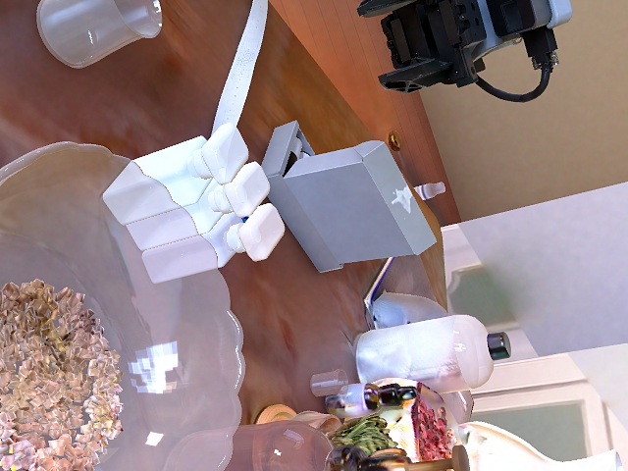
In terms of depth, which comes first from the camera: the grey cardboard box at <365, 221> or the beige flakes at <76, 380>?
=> The beige flakes is nearer the lens.
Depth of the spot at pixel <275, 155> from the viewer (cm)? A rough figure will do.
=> It's about 67 centimeters away.
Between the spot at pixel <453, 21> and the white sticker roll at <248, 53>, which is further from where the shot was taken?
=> The white sticker roll at <248, 53> is the more distant one.
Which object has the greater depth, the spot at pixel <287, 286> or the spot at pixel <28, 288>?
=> That's the spot at pixel <287, 286>.
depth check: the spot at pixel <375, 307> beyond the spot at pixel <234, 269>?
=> Yes
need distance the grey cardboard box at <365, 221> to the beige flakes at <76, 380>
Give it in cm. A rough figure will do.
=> About 33 centimeters, straight-line.
